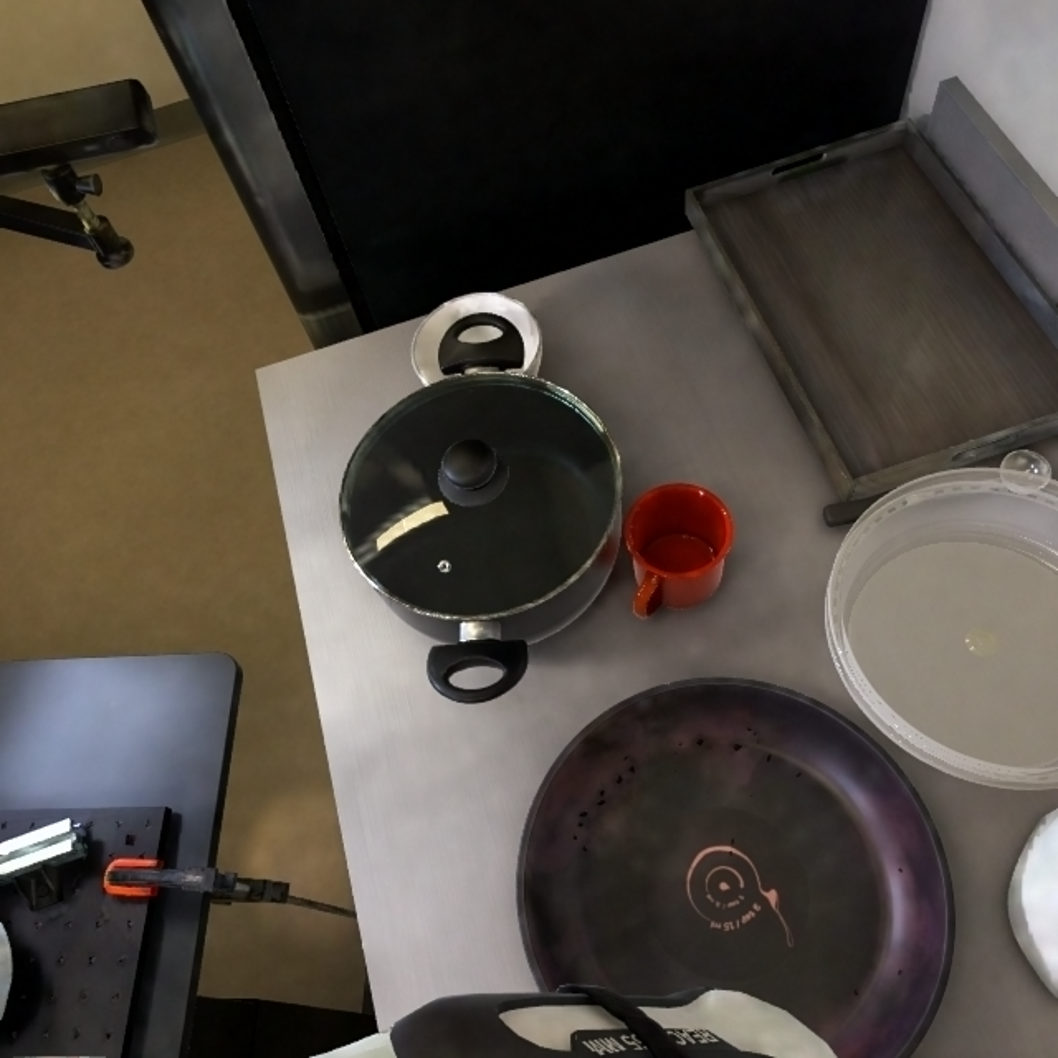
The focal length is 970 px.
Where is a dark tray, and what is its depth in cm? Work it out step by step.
Pixel: (843, 300)
Endpoints: (770, 367), (1004, 239)
Apparent size = sqrt((1004 - 770)^2 + (367 - 239)^2) = 267 px
True size: about 27.9 cm
Depth = focal length * true size / apparent size = 970 * 27.9 / 267 = 101.4 cm
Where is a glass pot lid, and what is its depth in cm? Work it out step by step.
Pixel: (465, 467)
Endpoints: (339, 495), (621, 495)
Apparent size = 621 - 339 = 282 px
True size: about 24.6 cm
Depth = focal length * true size / apparent size = 970 * 24.6 / 282 = 84.6 cm
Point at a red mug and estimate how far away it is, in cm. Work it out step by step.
Pixel: (686, 533)
Endpoints: (673, 482), (687, 607)
Apparent size = sqrt((687 - 673)^2 + (607 - 482)^2) = 126 px
True size: about 11.3 cm
Depth = focal length * true size / apparent size = 970 * 11.3 / 126 = 87.0 cm
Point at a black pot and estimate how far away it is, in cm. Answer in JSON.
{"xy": [481, 648], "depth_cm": 76.2}
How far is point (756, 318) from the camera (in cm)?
97.4
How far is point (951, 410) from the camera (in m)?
0.926
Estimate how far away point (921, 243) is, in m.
1.026
